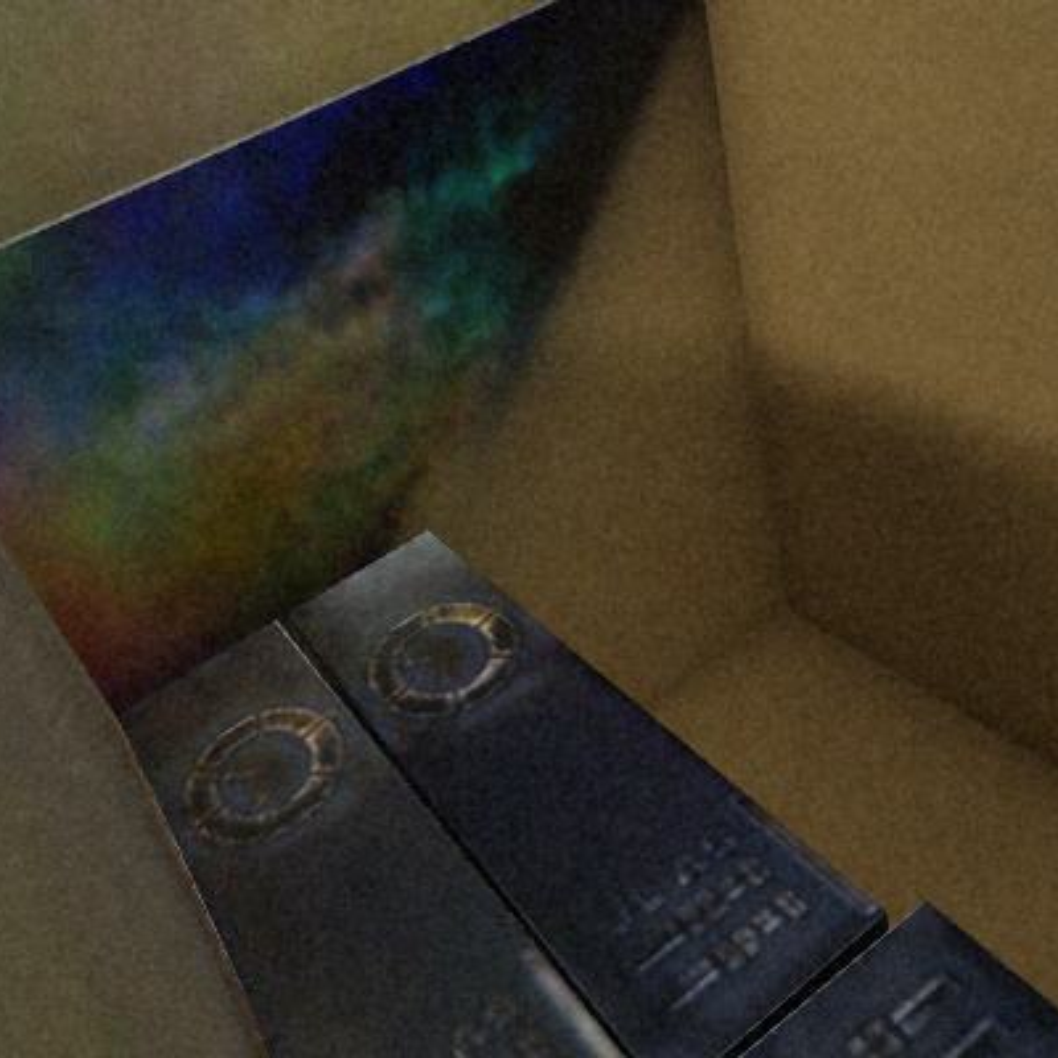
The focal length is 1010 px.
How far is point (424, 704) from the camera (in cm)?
21.9
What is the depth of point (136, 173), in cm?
25.7
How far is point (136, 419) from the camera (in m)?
0.226
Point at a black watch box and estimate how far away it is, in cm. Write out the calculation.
Location: (339, 916)
Opposite edges: (240, 989), (443, 828)
Size in pixels = sqrt((443 - 240)^2 + (989 - 828)^2) = 259 px
Actual size ≈ 4.4 cm
Distance = focal length * actual size / size in pixels = 1010 * 4.4 / 259 = 17.2 cm
